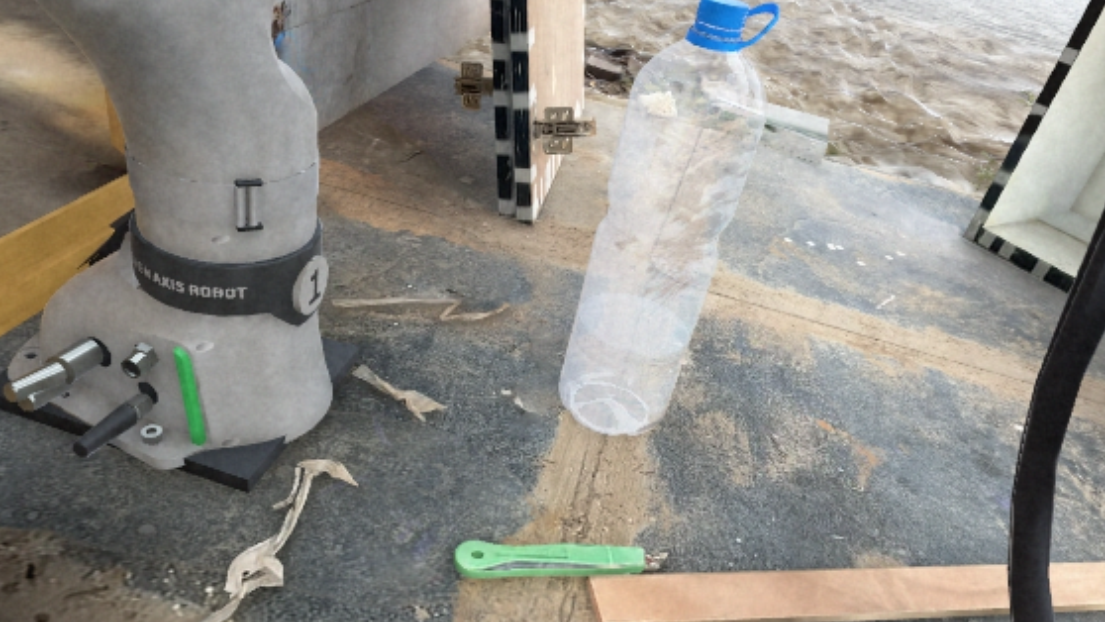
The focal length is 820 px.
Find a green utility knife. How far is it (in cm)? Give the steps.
Position in the image: (602, 557)
Edge pixels: (453, 559), (665, 559)
Span in pixels = 665 - 453 = 212 px
Physical span ≈ 14.3 cm
Depth = focal length × physical span / span in pixels = 820 × 14.3 / 212 = 55.3 cm
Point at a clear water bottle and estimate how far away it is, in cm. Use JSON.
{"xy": [656, 165], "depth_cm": 52.8}
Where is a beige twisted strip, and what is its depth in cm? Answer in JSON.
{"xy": [256, 561], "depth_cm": 49.0}
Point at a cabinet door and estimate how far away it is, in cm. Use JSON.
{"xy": [505, 127], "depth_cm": 89.9}
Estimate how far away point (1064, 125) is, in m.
1.096
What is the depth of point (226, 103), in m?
0.424
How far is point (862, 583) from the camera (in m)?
0.561
